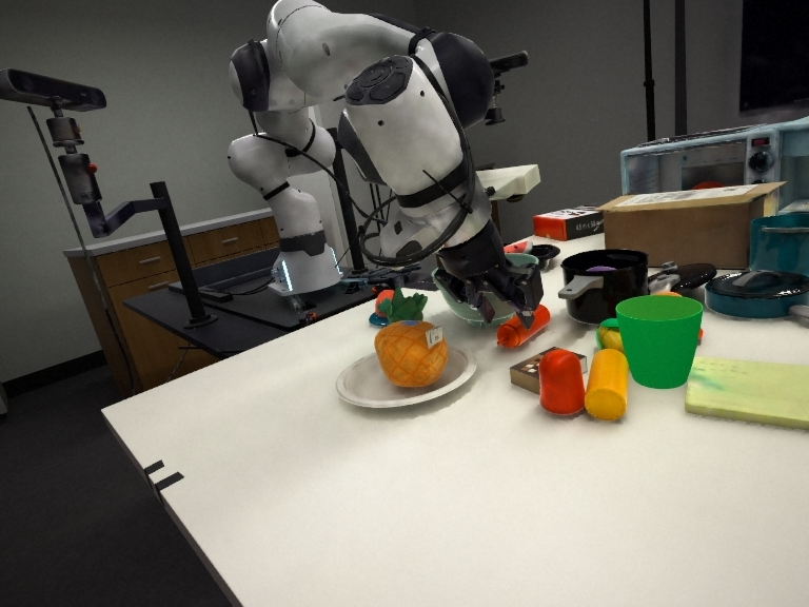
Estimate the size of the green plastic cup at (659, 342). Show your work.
Real size ≈ 10.1 cm
Edge pixels: (659, 295), (659, 388)
Size in the image = 388 - 295 = 93 px
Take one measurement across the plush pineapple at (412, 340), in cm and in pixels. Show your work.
Real size ≈ 8.7 cm
Edge pixels: (380, 330), (447, 351)
Size in the image = sqrt((447 - 380)^2 + (351 - 330)^2) = 70 px
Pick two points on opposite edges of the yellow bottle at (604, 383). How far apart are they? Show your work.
Real size ≈ 3.7 cm
Edge pixels: (587, 383), (627, 385)
Size in the image = sqrt((627 - 587)^2 + (385 - 383)^2) = 40 px
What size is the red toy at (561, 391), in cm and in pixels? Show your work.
Real size ≈ 6.3 cm
Edge pixels: (560, 349), (563, 415)
Size in the image = sqrt((563 - 560)^2 + (415 - 349)^2) = 66 px
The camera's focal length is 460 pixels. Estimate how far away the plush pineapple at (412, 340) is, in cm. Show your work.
Depth = focal length * real size / size in the image = 460 * 8.7 / 70 = 57.2 cm
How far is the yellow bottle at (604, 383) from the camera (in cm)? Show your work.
Depth = focal length * real size / size in the image = 460 * 3.7 / 40 = 42.5 cm
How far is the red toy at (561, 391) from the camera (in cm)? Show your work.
Depth = focal length * real size / size in the image = 460 * 6.3 / 66 = 43.9 cm
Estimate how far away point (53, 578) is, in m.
1.455
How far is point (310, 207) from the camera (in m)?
1.130
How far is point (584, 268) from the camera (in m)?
0.720
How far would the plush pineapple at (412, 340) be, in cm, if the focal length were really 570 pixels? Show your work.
Depth = focal length * real size / size in the image = 570 * 8.7 / 70 = 70.8 cm
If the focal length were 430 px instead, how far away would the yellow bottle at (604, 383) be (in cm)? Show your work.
Depth = focal length * real size / size in the image = 430 * 3.7 / 40 = 39.8 cm
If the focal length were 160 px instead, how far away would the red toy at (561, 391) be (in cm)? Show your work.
Depth = focal length * real size / size in the image = 160 * 6.3 / 66 = 15.3 cm
